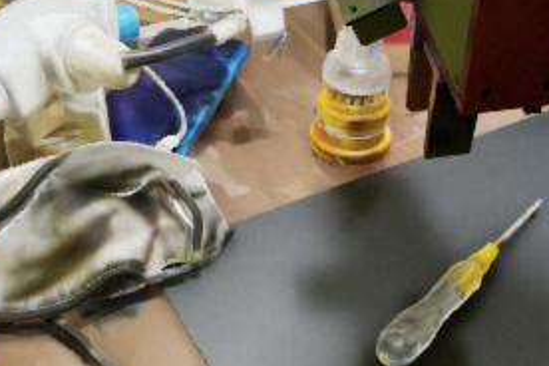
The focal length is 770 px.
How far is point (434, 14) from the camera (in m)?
0.316
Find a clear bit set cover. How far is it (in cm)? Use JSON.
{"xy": [347, 68], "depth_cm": 48.1}
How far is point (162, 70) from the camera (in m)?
0.566
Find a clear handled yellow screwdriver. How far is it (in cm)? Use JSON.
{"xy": [398, 347], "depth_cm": 37.5}
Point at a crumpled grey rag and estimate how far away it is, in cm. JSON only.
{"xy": [146, 223], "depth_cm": 40.9}
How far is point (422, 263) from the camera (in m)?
0.448
